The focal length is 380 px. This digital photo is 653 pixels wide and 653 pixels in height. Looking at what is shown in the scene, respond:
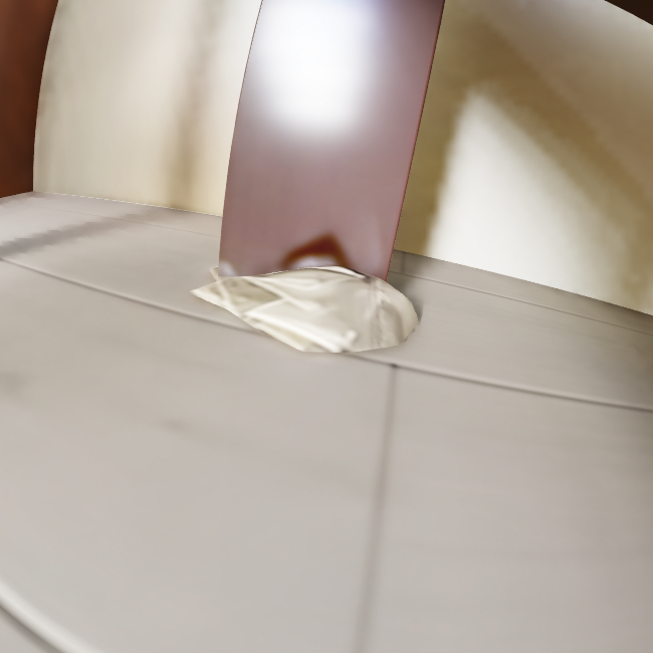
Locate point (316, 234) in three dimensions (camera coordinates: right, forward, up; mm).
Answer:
(-6, 215, 53)

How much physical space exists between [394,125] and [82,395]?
195 mm

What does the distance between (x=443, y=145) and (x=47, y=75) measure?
60.1 cm

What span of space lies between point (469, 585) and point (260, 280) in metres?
0.181

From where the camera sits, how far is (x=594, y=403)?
161 mm

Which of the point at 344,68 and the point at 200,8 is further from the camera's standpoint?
the point at 200,8

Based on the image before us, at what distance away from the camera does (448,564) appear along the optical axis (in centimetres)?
8.3

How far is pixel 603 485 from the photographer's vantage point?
0.353 ft

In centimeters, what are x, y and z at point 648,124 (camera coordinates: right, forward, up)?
(35.6, 26.7, 22.5)

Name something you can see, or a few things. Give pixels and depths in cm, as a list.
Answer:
- crumpled white paper (276, 309): 19.3 cm

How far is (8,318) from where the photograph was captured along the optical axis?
0.493 feet

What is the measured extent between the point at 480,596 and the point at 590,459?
0.280 feet

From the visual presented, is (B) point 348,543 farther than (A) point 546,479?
No

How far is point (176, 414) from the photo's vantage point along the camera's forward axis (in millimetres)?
123

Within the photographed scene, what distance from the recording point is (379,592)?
2.97 inches

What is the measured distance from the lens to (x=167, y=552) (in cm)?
7.7

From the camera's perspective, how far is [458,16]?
0.277 metres

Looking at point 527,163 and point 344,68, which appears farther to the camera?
point 527,163
